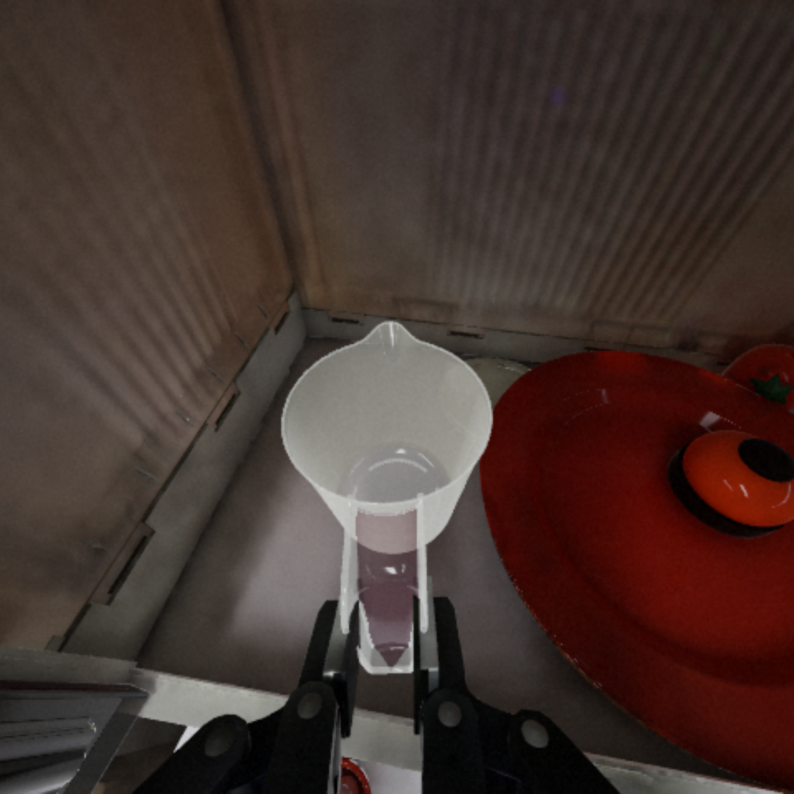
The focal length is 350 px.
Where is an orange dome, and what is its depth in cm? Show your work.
Pixel: (765, 473)
Edge pixels: (700, 520), (776, 445)
Size in the image = √((776 - 700)² + (520 - 445)²) = 107 px
Real size ≈ 6.3 cm
Distance from the camera = focal length × real size / size in the image = 350 × 6.3 / 107 = 20.6 cm
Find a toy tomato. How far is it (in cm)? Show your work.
Pixel: (776, 371)
Edge pixels: (762, 395), (788, 345)
Size in the image = √((788 - 762)² + (395 - 345)²) = 56 px
Real size ≈ 4.5 cm
Distance from the camera = focal length × real size / size in the image = 350 × 4.5 / 56 = 28.1 cm
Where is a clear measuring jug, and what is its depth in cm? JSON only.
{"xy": [379, 422], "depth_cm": 20.4}
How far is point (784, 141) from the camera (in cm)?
20.2
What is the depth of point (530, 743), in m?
0.072
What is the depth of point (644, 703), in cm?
15.6
